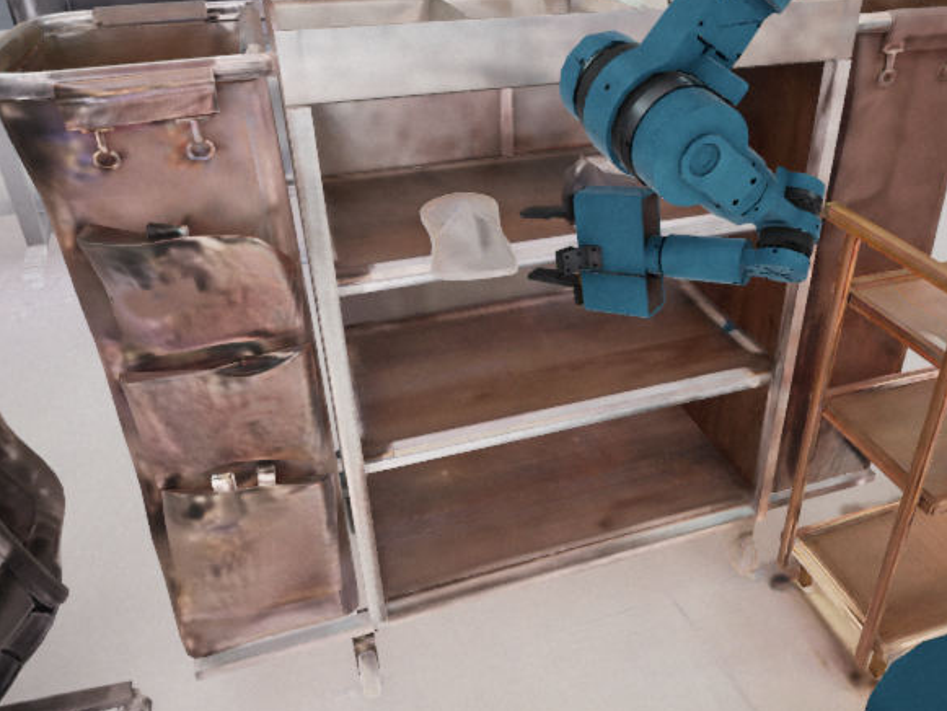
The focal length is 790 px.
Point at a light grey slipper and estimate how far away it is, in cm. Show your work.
Position in the image: (478, 229)
Opposite edges: (432, 243), (501, 230)
Apparent size = √((501 - 432)² + (243 - 230)²) = 70 px
Physical size ≈ 9.8 cm
Depth = focal length × physical size / apparent size = 790 × 9.8 / 70 = 110.6 cm
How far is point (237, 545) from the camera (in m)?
1.138
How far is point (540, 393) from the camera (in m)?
1.324
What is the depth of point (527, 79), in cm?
96.9
